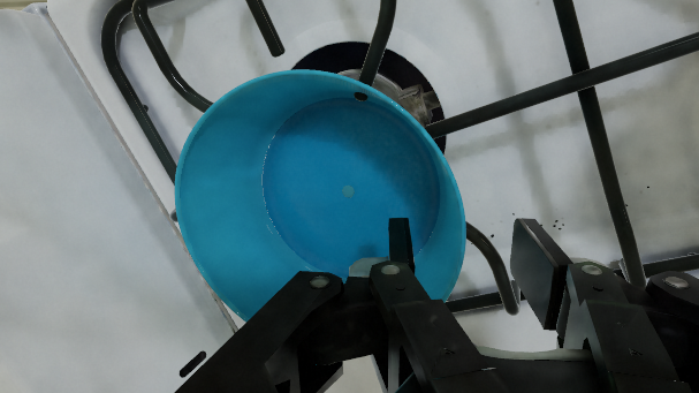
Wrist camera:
### Which side would I find the stove grate located at (598, 75) on relative to my fingers, left or right?
For the stove grate located at (598, 75), it's right.

### Find the gripper-frame vertical offset from the pointing axis to the stove grate located at (598, 75).
Approximately 5.7 cm up.

### What is the depth gap between the gripper fingertips and the stove grate located at (598, 75), along the approach direction only?
It's 2.9 cm.

### How far forward until the jaws are level with point (616, 127)?
About 7.8 cm, forward only.

### Where does point (616, 127) sit, left or right, with respect to the gripper?
From what I can see, right.

### For this image, determine the depth of point (91, 44).
25.9 cm or so.

### Euclidean distance, fingertips → point (342, 199)?
The fingertips are 7.6 cm from point (342, 199).

### Give me the in-plane correction for aiming the gripper at point (91, 44).
Shift 19.0 cm to the left and 6.5 cm up.

